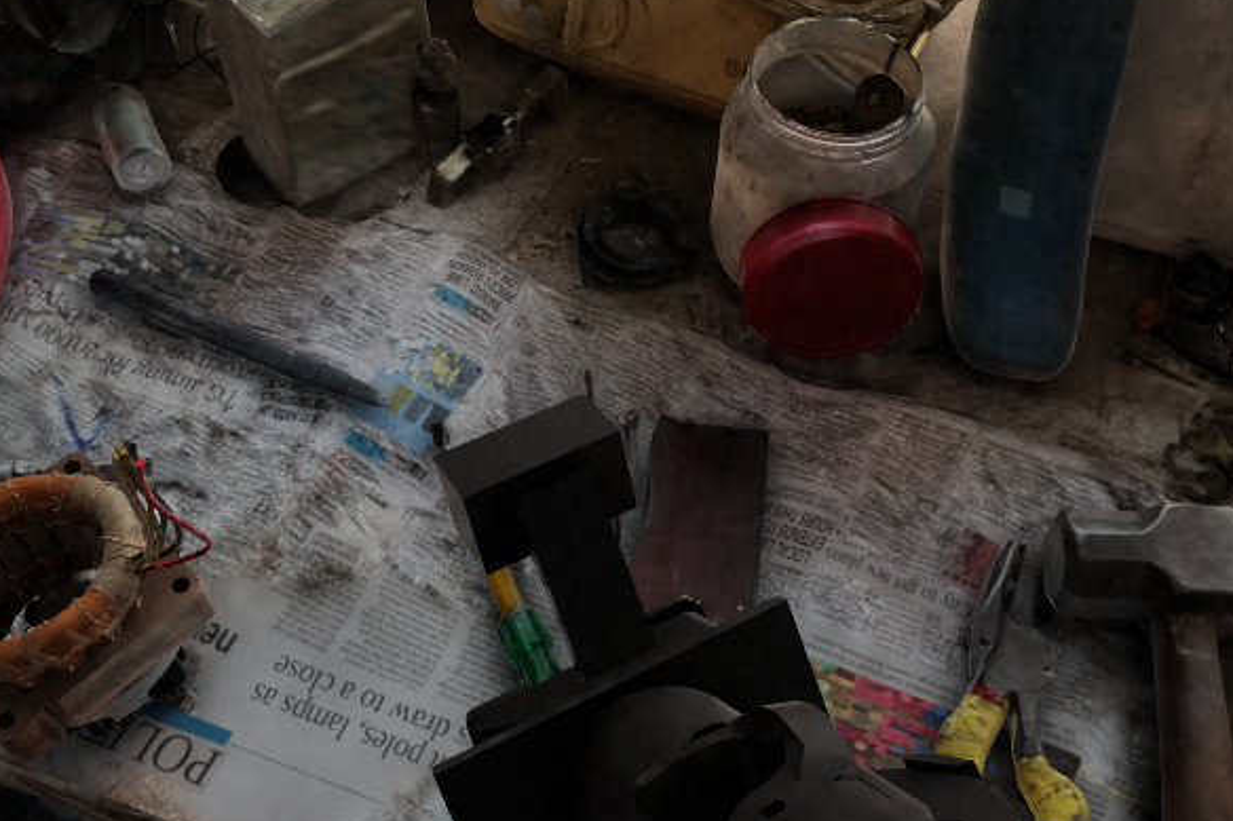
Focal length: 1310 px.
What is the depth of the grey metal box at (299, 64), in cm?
60.5
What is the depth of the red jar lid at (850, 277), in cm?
53.0
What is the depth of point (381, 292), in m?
0.60
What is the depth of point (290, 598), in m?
0.51
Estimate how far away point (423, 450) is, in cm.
55.4
